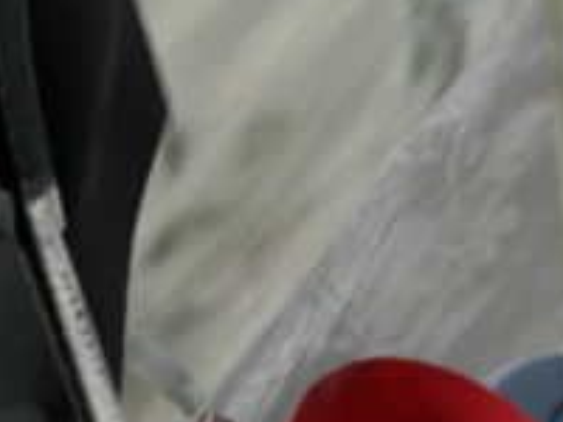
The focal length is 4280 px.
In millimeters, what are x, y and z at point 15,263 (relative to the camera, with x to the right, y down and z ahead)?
(-158, 31, 2534)

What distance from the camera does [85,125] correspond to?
2.40 metres

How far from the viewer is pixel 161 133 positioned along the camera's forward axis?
272.4 cm

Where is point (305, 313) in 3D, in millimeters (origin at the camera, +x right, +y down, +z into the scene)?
(9, 39, 1606)

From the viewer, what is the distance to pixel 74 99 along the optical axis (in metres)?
2.38

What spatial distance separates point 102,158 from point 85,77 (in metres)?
0.14

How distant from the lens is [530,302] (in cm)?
159.3

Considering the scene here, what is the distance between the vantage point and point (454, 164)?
171.1 centimetres

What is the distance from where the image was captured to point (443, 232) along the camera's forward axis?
65.20 inches

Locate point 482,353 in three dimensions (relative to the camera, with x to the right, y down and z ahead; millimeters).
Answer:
(73, 52, 1561)

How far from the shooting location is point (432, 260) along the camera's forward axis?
163.5 centimetres

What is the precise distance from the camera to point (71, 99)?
7.780ft

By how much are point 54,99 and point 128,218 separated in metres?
0.26

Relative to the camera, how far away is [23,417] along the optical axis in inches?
92.80
